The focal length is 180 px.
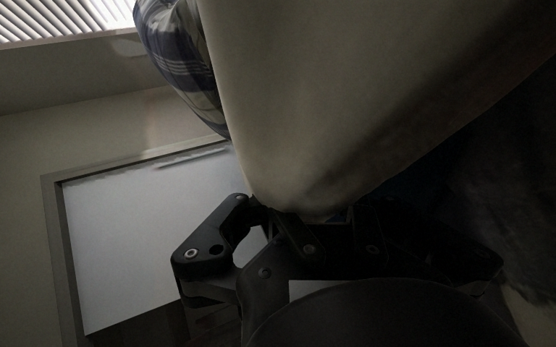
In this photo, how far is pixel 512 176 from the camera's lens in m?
0.135

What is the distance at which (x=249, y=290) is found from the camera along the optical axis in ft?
0.213

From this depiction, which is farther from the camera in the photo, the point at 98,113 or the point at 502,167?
the point at 98,113

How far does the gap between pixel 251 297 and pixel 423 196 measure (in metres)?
0.200

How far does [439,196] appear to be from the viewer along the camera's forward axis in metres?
0.189

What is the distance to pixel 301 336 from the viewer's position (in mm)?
37

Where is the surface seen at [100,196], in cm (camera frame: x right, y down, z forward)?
(-120.1, 16.0, 125.4)

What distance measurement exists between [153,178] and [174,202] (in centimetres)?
23.5

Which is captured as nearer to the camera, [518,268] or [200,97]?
[518,268]

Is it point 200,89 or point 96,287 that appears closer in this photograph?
point 200,89

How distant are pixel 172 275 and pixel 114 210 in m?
0.590

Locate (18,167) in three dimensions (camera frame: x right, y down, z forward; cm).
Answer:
(-166.8, -4.0, 118.8)

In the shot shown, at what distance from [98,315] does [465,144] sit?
5.977 ft

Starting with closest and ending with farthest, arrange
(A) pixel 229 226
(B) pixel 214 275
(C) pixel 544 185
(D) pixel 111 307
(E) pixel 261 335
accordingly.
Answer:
(E) pixel 261 335, (B) pixel 214 275, (A) pixel 229 226, (C) pixel 544 185, (D) pixel 111 307

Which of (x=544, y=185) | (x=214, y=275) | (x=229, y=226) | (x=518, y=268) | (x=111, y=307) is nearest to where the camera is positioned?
(x=214, y=275)

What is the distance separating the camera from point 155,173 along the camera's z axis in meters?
1.330

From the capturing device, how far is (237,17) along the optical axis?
0.027 metres

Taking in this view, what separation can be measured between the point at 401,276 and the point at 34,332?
1927 millimetres

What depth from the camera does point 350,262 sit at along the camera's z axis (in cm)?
7.7

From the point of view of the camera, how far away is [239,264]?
1289 millimetres

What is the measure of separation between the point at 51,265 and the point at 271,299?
5.888ft

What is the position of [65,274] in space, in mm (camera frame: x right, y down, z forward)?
(-1270, 604, 1105)

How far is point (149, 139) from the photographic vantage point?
1331 mm
